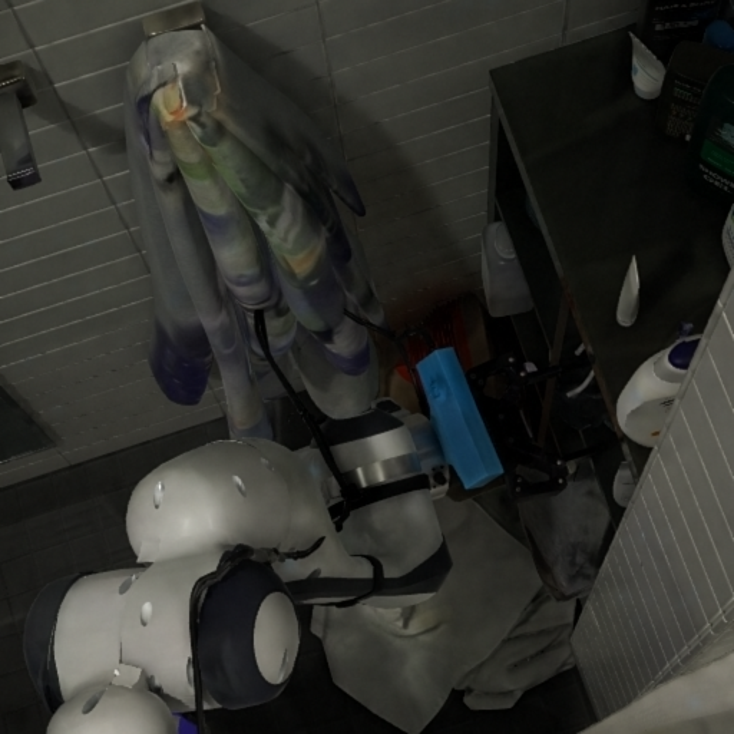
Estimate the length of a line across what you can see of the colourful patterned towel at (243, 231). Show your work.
True span: about 21.8 cm
Endpoints: (146, 252), (363, 206)
Span in pixels = sqrt((363 - 146)^2 + (252 - 206)^2) = 222 px
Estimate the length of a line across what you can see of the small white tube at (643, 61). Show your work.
True span: about 2.9 cm
Endpoints: (632, 62), (663, 60)
Span in pixels = sqrt((663 - 632)^2 + (62 - 60)^2) = 31 px
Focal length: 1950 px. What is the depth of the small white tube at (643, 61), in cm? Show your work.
Distance from the camera = focal length * true span / span in pixels = 1950 * 2.9 / 31 = 182.4 cm
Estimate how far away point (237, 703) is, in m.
1.422
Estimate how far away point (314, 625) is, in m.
2.657
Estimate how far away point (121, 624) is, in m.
1.431
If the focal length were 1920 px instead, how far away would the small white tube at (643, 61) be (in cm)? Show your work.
Distance from the camera = focal length * true span / span in pixels = 1920 * 2.9 / 31 = 179.6 cm
